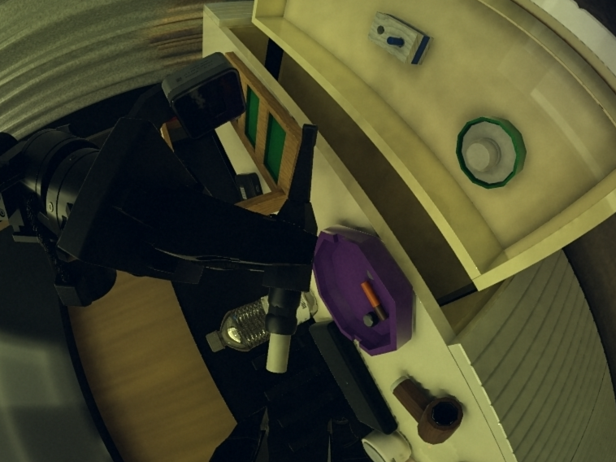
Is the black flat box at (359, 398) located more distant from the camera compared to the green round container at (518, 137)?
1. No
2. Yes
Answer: 2. Yes
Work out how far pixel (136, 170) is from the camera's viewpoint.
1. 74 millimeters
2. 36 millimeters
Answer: 1. 74 millimeters
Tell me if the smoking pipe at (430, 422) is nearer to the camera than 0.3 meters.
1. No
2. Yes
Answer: 2. Yes
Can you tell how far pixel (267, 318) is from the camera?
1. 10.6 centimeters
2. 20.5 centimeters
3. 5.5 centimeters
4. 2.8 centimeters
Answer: 1. 10.6 centimeters
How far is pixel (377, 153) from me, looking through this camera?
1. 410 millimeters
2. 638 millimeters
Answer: 1. 410 millimeters
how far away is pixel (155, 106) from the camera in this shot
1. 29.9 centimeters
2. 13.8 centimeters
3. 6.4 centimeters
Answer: 2. 13.8 centimeters
